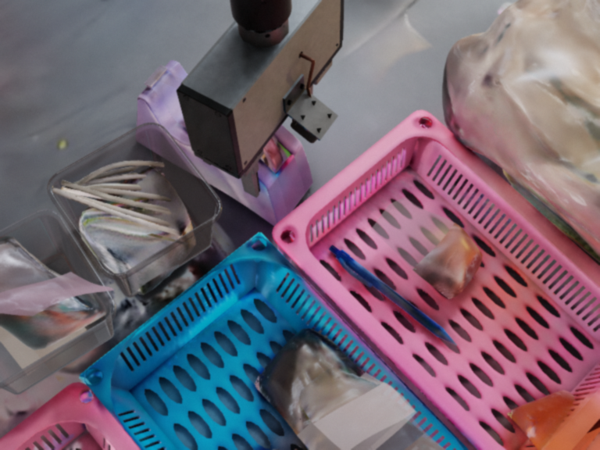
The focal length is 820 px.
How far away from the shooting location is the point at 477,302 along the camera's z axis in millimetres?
767

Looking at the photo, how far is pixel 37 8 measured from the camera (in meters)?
0.87

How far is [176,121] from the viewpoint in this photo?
75.6cm

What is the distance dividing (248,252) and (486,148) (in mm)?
232

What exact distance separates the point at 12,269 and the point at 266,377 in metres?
0.23

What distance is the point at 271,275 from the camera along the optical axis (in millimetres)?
731

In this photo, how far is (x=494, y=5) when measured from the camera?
3.002 feet

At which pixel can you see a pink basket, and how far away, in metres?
[80,425], 0.674 metres

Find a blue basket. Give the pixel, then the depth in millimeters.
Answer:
(262,283), 743 millimeters

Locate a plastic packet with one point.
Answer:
(24,280)

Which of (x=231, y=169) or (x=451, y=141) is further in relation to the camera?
(x=451, y=141)

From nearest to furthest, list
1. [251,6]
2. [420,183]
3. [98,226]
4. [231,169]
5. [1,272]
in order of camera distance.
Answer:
1. [251,6]
2. [231,169]
3. [1,272]
4. [98,226]
5. [420,183]

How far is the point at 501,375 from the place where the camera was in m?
0.72

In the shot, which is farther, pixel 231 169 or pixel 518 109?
pixel 518 109

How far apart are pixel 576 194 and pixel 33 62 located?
1.791ft

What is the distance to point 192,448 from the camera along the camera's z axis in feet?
2.28

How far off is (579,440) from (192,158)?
414 millimetres

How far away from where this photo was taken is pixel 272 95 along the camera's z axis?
59.8cm

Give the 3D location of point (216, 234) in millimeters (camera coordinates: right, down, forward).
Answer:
(-79, 9, 776)

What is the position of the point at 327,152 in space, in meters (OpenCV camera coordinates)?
(0.028, -0.073, 0.821)
